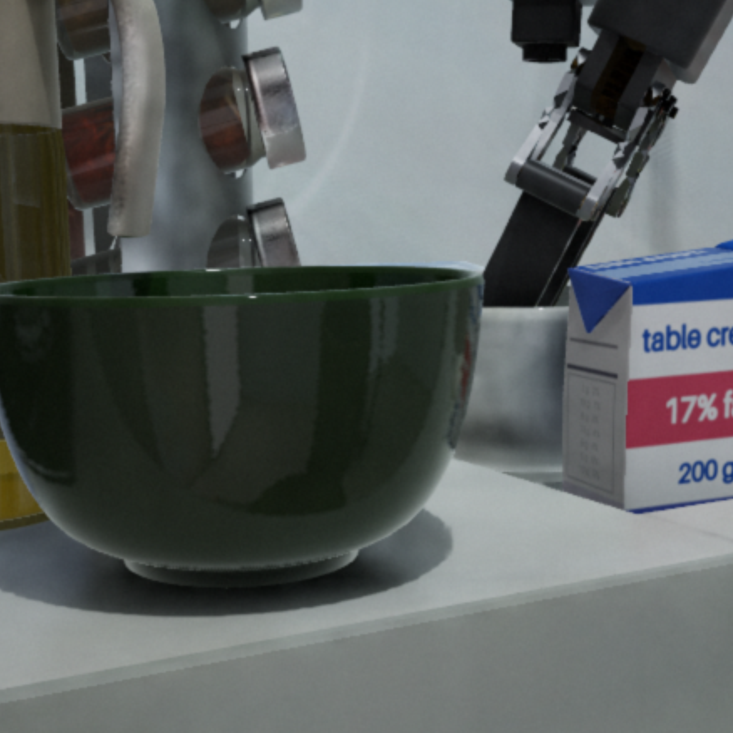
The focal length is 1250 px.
the surface at column 628, row 278 depth estimate	39.9 centimeters
lens-to-spice jar seen at column 228, row 133 distance	49.1 centimeters
the surface at column 660, row 445 distance from viewpoint	40.2 centimeters
distant one of the surface at column 598, row 302, the surface at column 462, row 350	The surface at column 598, row 302
distance between the surface at column 628, row 278 and the spice jar seen at column 228, row 133	17.7 centimeters
proximity winner the surface at column 223, row 323 vs the surface at column 139, row 37	The surface at column 223, row 323
the surface at column 599, row 663 distance from viewpoint	29.4 centimeters
